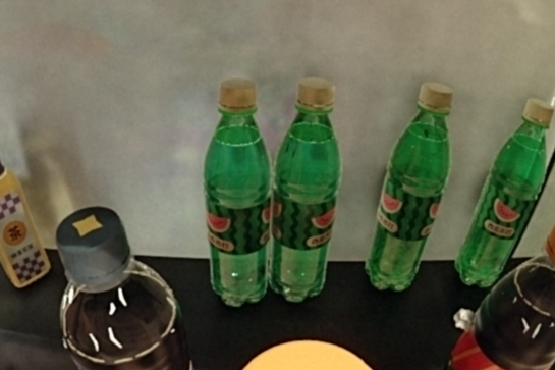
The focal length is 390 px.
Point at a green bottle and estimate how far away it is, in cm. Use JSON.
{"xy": [415, 179], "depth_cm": 35.1}
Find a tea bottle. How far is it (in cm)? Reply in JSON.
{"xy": [15, 215], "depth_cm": 34.5}
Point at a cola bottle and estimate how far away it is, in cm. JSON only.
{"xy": [498, 328], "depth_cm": 19.8}
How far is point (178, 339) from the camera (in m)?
0.178
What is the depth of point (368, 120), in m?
0.380
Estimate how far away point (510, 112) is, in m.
0.381
